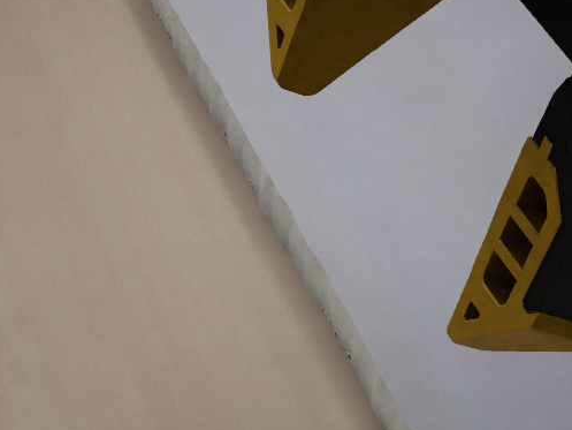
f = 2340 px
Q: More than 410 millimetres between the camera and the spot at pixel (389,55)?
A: yes
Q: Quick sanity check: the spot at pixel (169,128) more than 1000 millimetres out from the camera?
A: no
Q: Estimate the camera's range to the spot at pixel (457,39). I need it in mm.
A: approximately 796 millimetres
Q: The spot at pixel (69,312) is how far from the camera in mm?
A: approximately 742 millimetres
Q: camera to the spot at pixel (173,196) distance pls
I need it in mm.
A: approximately 777 millimetres
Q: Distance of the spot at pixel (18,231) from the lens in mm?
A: approximately 767 millimetres
